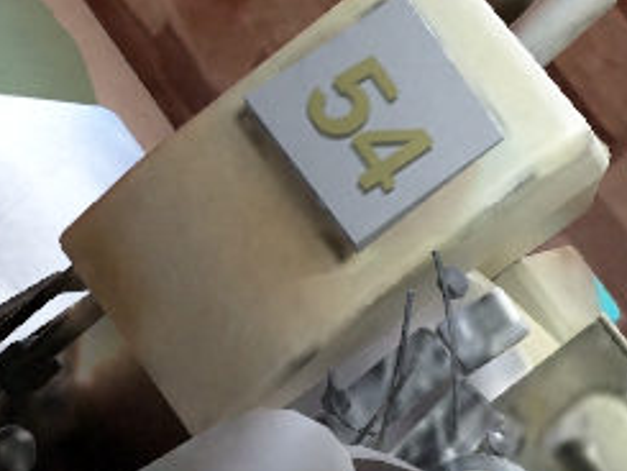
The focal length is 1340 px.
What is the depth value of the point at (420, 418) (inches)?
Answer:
I'd estimate 9.4 inches.
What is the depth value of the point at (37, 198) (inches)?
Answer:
I'd estimate 14.6 inches.
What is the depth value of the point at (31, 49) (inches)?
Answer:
I'd estimate 25.3 inches.
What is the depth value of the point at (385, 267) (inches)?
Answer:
I'd estimate 8.6 inches.
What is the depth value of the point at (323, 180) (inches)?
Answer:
I'd estimate 8.6 inches.
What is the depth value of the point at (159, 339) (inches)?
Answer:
I'd estimate 9.1 inches.
